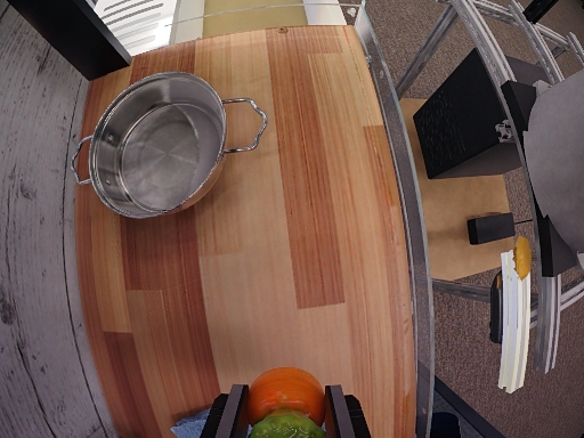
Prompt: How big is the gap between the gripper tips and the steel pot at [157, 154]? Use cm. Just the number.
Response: 17

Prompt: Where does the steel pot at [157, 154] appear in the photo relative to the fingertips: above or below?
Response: above

